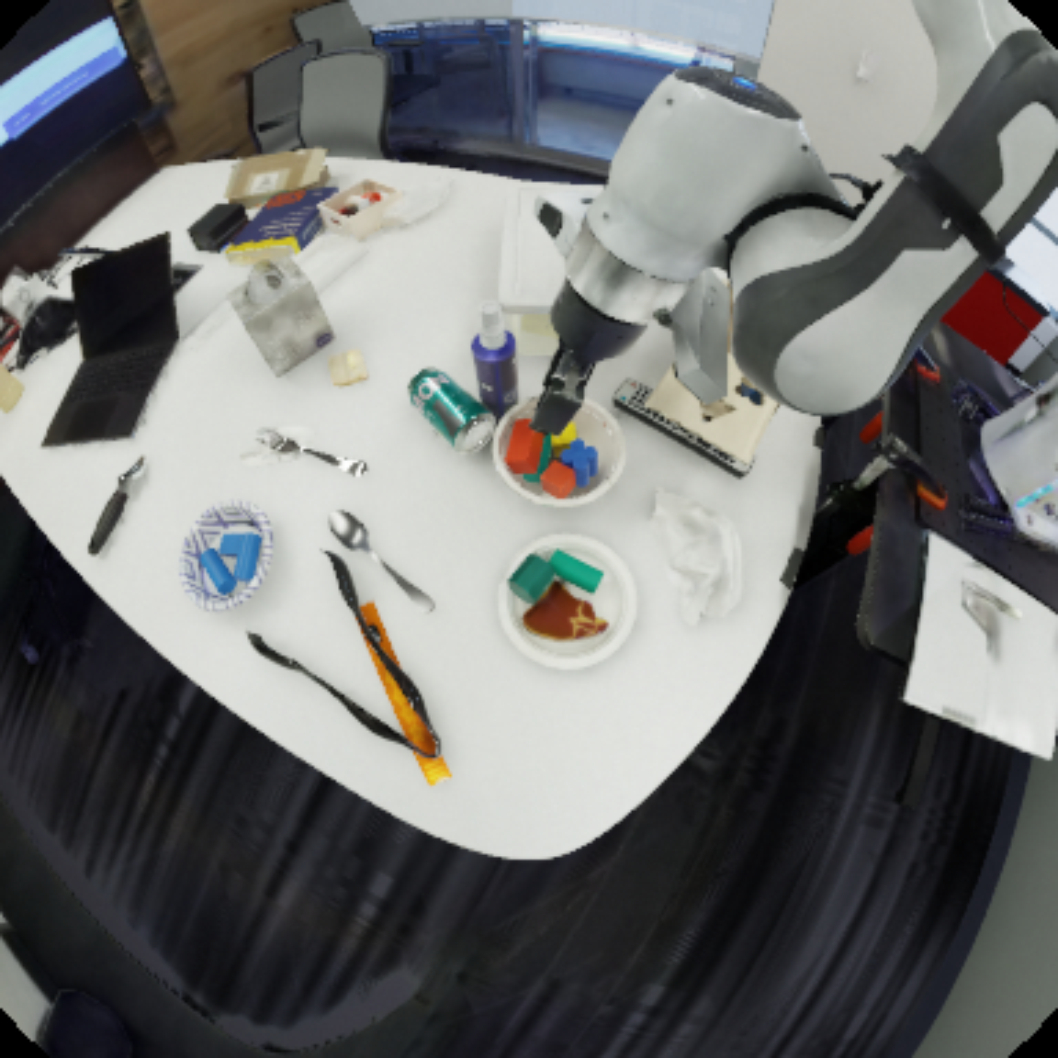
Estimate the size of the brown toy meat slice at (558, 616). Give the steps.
Actual size ≈ 6.3 cm
Edge pixels: (540, 600), (583, 638)
Size in pixels = √((583 − 540)² + (638 − 600)²) = 57 px
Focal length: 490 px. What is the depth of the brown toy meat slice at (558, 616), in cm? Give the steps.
Distance from the camera = focal length × actual size / size in pixels = 490 × 6.3 / 57 = 54.2 cm
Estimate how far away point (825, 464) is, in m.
1.466
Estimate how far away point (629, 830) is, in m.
1.072
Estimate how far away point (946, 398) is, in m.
0.477
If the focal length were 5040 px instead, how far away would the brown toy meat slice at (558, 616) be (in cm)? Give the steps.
Distance from the camera = focal length × actual size / size in pixels = 5040 × 6.3 / 57 = 557.1 cm
